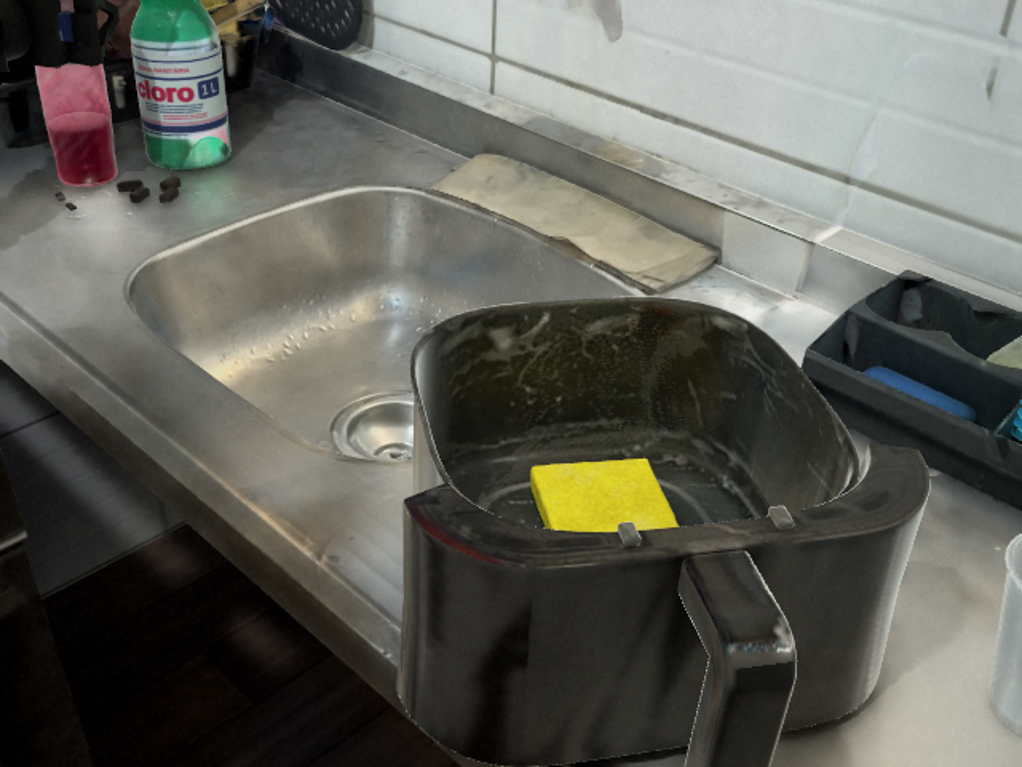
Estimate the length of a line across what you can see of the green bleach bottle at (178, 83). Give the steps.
Physical size ≈ 8.6 cm
Edge pixels: (137, 88), (223, 78)
Size in pixels = sqrt((223 - 137)^2 + (88 - 78)^2) = 87 px
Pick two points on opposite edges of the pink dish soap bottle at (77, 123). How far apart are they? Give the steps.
Physical size ≈ 6.3 cm
Edge pixels: (46, 129), (111, 118)
Size in pixels = sqrt((111 - 46)^2 + (129 - 118)^2) = 66 px
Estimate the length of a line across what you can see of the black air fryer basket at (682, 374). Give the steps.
Physical size ≈ 24.8 cm
Edge pixels: (402, 525), (913, 543)
Size in pixels = sqrt((913 - 402)^2 + (543 - 525)^2) = 511 px
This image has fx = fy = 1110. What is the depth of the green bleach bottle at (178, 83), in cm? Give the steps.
Distance from the camera = focal length * physical size / size in pixels = 1110 * 8.6 / 87 = 109.7 cm
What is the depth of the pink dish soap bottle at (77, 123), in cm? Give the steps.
Distance from the camera = focal length * physical size / size in pixels = 1110 * 6.3 / 66 = 106.0 cm
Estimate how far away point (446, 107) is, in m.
1.230
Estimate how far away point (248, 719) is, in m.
1.725
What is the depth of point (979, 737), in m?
0.596
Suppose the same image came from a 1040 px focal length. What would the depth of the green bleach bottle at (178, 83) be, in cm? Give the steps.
Distance from the camera = focal length * physical size / size in pixels = 1040 * 8.6 / 87 = 102.8 cm
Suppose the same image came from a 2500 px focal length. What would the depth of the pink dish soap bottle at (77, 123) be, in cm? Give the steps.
Distance from the camera = focal length * physical size / size in pixels = 2500 * 6.3 / 66 = 238.6 cm
